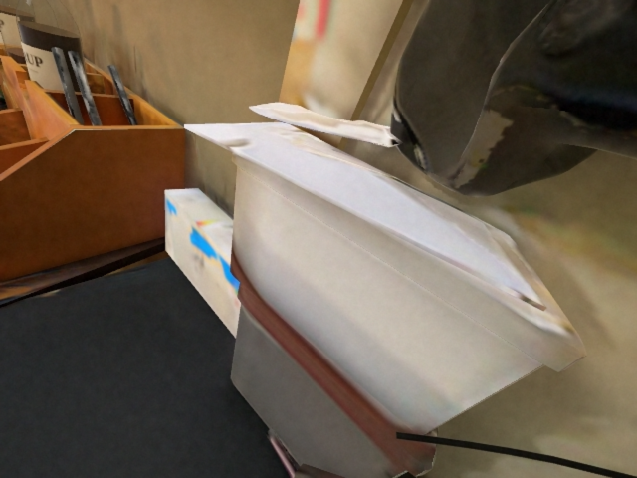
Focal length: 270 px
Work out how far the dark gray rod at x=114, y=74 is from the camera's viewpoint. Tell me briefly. It's 38.1 centimetres away.
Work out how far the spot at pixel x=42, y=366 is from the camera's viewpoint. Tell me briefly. It's 25.9 centimetres away.
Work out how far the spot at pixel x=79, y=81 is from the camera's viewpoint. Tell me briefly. It's 35.4 centimetres away.
